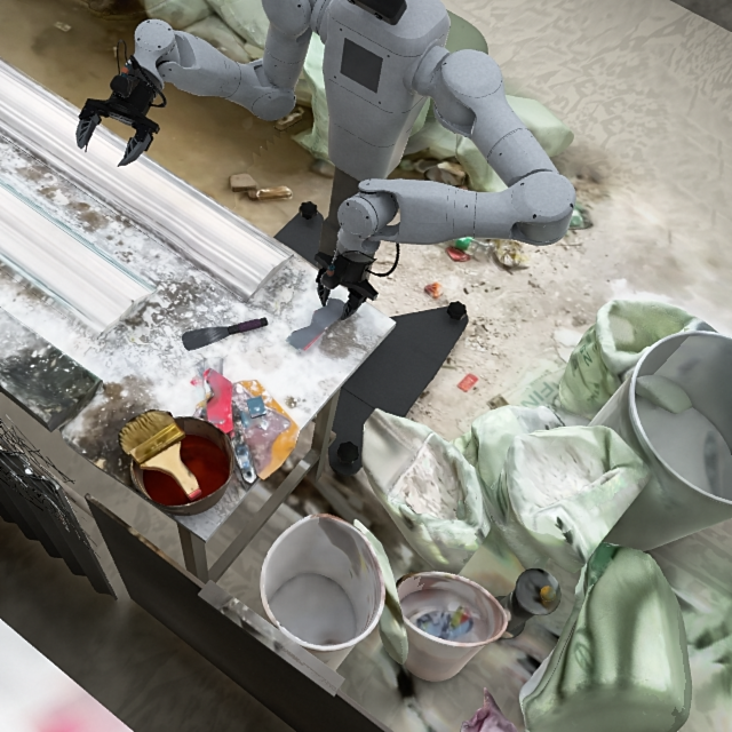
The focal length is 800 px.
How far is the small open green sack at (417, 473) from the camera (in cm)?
189.0
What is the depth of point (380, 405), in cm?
242.6
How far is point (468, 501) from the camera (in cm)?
187.2
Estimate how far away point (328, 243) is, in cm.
205.9
